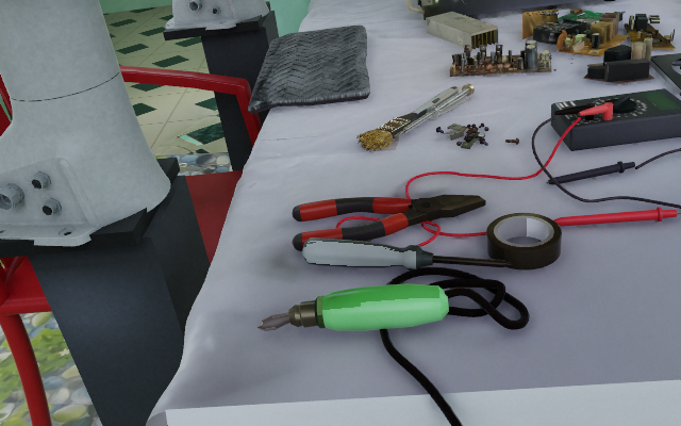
[request] How far into the scene is the surface at (254, 177), counting from the camera, in millimetres?
[reply] 773 millimeters
[request] What is the distance between the camera and the red handled pliers at (419, 207), in millimetres?
[reply] 639 millimeters
[request] the grey textured mat at (322, 75) vs the screwdriver at (336, 247), which is further away
[reply] The grey textured mat
[request] Need depth of the surface at (95, 194) from the camera. (in millimetres)
[reply] 671 millimeters
